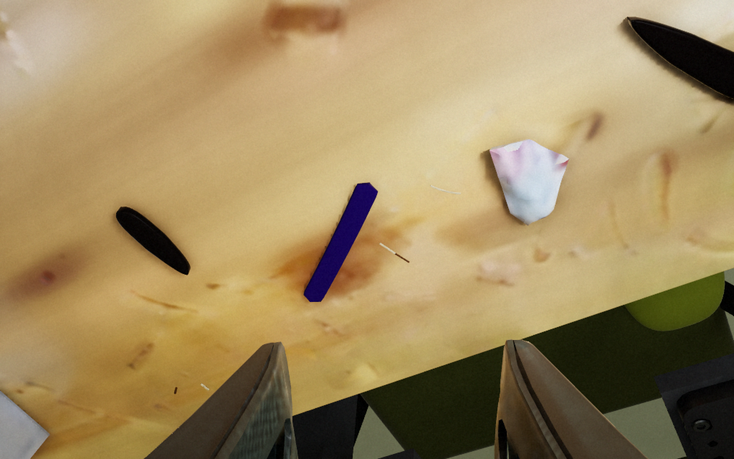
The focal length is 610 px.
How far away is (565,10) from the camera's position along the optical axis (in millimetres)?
236

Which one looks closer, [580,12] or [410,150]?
[580,12]

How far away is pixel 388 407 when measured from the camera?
803 millimetres

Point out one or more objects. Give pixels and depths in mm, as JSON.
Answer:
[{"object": "dark blue strip", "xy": [333, 265], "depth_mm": 307}, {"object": "small white scrap", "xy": [537, 191], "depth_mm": 268}, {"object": "flat black strip", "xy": [719, 64], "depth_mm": 239}]

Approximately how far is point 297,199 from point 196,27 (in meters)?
0.088

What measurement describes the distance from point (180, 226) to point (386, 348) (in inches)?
5.15

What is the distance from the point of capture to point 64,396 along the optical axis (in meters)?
0.380

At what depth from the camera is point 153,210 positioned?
0.299 metres

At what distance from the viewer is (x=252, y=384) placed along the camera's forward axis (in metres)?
0.083

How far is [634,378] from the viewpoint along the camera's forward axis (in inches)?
29.53

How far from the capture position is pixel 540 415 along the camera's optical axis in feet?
0.238

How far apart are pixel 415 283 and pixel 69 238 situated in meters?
0.179

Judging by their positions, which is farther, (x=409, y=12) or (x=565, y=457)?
(x=409, y=12)

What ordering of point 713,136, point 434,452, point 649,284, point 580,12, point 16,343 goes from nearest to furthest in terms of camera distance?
point 580,12 → point 713,136 → point 649,284 → point 16,343 → point 434,452

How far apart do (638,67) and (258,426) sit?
0.752 feet

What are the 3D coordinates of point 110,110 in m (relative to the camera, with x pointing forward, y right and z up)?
(0.270, -0.114, 0.053)

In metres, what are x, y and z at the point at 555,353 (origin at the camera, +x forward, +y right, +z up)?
(0.734, 0.227, -0.150)

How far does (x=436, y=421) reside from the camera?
81.4 centimetres
